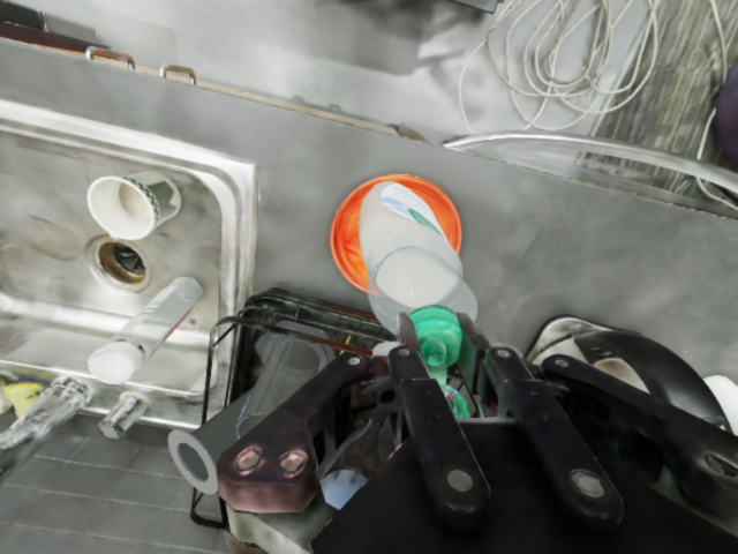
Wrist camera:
### How far is the black plate rack located at (x=317, y=339) away from the white cup located at (x=117, y=197)?
A) 4.120 m B) 0.853 m C) 0.388 m D) 1.875 m
C

### How far is the spot at pixel (x=465, y=22) away from the faucet located at (x=39, y=421)?
A) 0.755 m B) 1.351 m
B

### How far is the spot at pixel (x=102, y=525) away from the spot at pixel (x=44, y=304)?
A) 0.854 m B) 0.400 m
B

### How far is the spot at pixel (x=147, y=106) away from the spot at pixel (x=388, y=474)?
A) 0.216 m B) 0.428 m C) 0.846 m
B

### How far is the spot at pixel (x=421, y=69) away from the spot at pixel (x=361, y=429)?
A) 1.199 m B) 2.444 m
A

